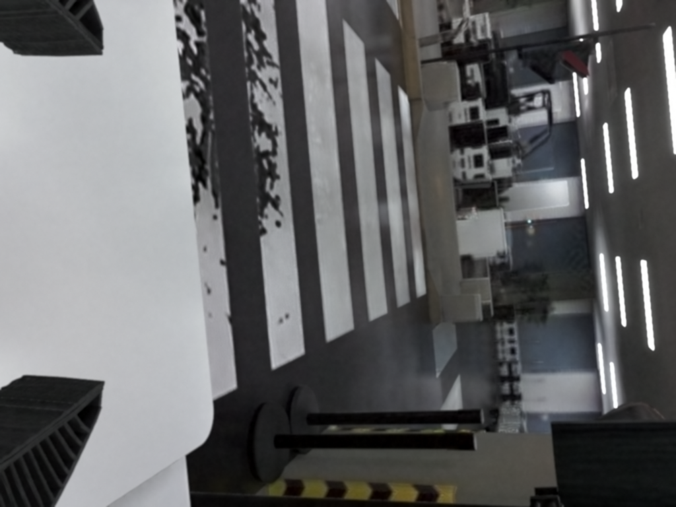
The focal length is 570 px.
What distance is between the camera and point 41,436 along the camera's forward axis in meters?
0.14

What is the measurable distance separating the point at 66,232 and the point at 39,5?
1.443 ft

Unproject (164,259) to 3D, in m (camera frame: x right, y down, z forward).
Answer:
(-0.205, 0.007, 0.673)

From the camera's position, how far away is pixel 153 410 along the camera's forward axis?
2.067 ft

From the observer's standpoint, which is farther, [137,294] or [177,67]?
[177,67]

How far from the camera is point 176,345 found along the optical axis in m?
0.68

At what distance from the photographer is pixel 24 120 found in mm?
501

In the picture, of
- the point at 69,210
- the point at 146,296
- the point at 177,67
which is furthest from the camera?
the point at 177,67

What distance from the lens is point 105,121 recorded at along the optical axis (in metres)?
0.60

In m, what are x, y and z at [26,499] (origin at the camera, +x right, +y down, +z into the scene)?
(-0.072, 0.057, 0.132)

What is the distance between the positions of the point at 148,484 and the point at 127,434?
12.5 centimetres

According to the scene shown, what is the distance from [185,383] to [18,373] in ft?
0.79

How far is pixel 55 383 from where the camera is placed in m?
0.16

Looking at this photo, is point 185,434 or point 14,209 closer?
point 14,209

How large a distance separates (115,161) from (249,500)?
1.29 m

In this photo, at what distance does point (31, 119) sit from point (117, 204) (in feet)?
0.41

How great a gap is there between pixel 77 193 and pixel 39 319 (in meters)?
0.13

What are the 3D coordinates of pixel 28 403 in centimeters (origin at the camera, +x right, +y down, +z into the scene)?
(-8.2, 3.9, 15.0)

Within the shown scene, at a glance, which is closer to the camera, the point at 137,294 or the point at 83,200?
the point at 83,200

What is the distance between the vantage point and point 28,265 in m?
0.49

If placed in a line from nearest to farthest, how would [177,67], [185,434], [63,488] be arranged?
[63,488] → [185,434] → [177,67]

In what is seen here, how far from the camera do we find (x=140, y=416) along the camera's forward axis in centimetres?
60.9

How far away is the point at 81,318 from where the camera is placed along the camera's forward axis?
0.54 meters
